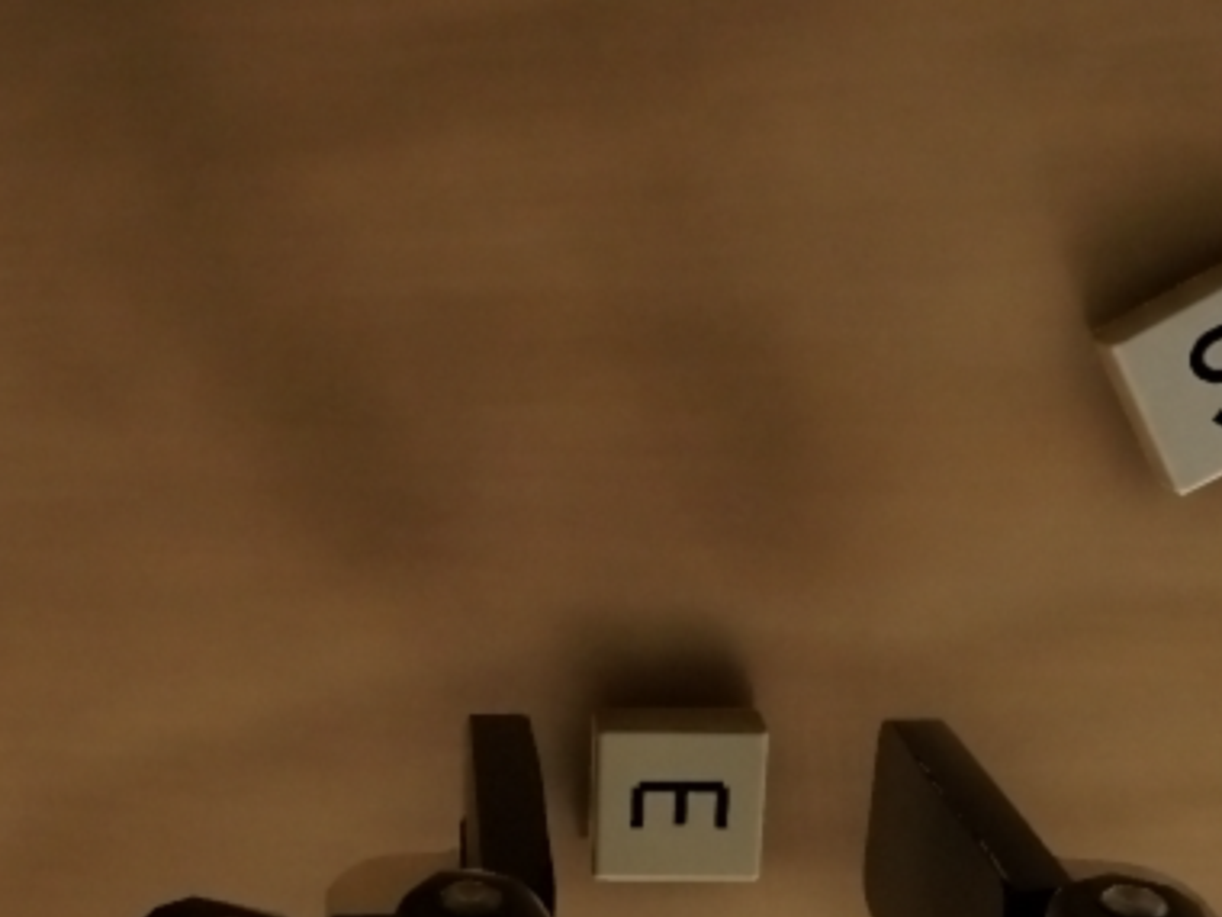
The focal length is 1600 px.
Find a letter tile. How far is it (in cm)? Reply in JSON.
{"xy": [689, 815], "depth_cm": 17.9}
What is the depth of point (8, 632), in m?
0.181
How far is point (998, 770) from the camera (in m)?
0.184
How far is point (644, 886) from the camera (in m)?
0.189
